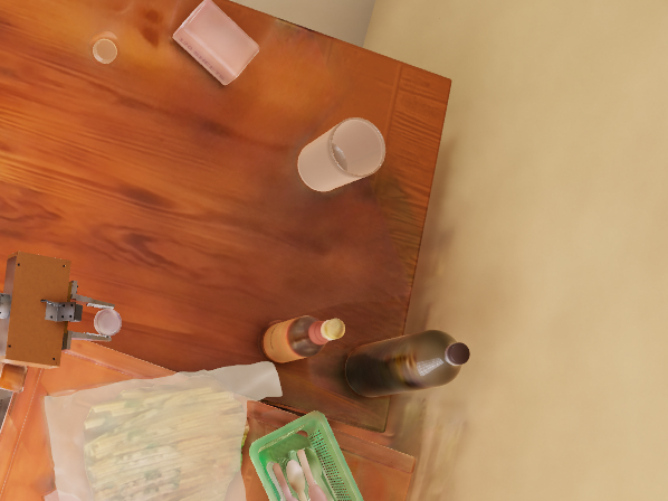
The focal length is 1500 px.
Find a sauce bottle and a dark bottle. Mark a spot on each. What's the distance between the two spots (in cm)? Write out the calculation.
Sauce bottle: at (298, 334), depth: about 245.6 cm
Dark bottle: at (420, 355), depth: about 238.8 cm
Gap across the image: about 19.4 cm
Depth gap = 245.6 - 238.8 = 6.8 cm
Distance = sqrt(gap across the image^2 + depth gap^2) = sqrt(19.4^2 + 6.8^2) = 20.6 cm
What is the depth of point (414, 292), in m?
2.82
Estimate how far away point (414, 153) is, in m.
2.76
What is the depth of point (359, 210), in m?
2.70
